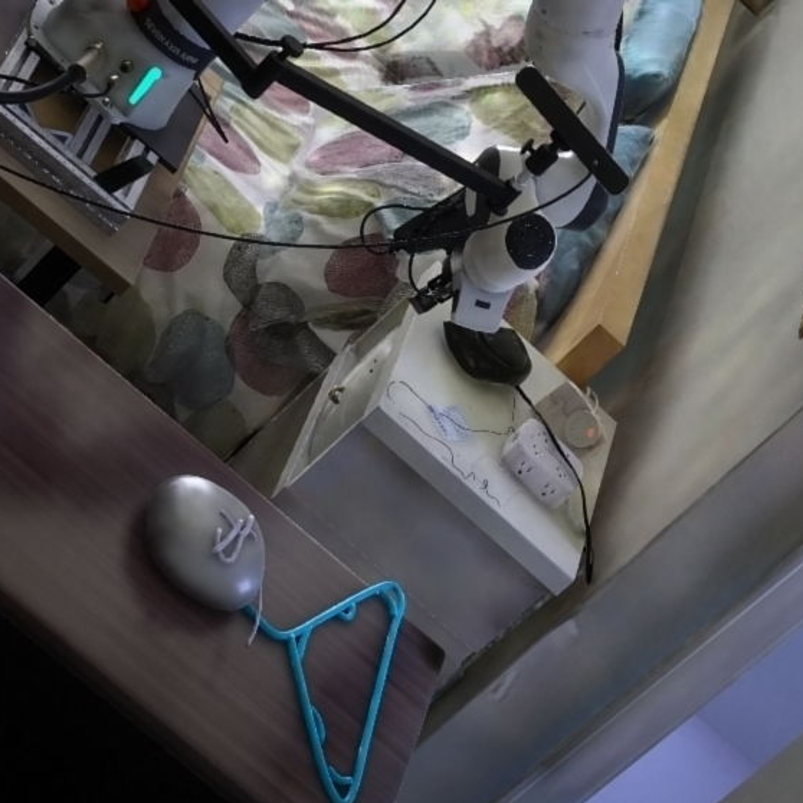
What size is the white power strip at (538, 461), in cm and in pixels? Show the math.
Real size ≈ 11.9 cm
Endpoints: (511, 434), (571, 494)
Apparent size = √((571 − 511)² + (494 − 434)²) = 85 px
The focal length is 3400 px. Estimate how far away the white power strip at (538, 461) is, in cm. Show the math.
Distance from the camera = focal length × real size ÷ apparent size = 3400 × 11.9 ÷ 85 = 476.0 cm
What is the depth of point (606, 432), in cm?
488.8
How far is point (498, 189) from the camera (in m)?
3.758
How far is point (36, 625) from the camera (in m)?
3.475
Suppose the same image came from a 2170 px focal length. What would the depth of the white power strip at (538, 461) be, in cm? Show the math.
Distance from the camera = focal length × real size ÷ apparent size = 2170 × 11.9 ÷ 85 = 303.8 cm
